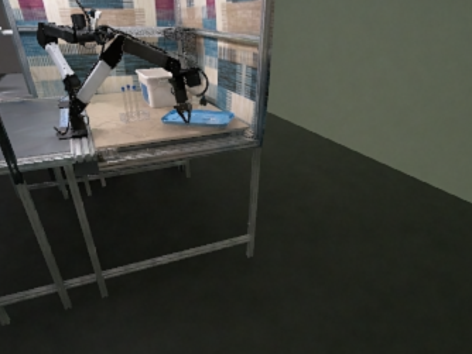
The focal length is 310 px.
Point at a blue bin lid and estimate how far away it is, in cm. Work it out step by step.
Location: (209, 116)
Endpoints: (164, 116), (231, 120)
Apparent size = √((231 - 164)² + (120 - 116)²) = 67 px
Actual size ≈ 34.8 cm
Depth = focal length · actual size / apparent size = 310 · 34.8 / 67 = 161.0 cm
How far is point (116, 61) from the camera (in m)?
1.27
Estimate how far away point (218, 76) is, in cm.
180.8
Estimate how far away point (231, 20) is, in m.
1.51
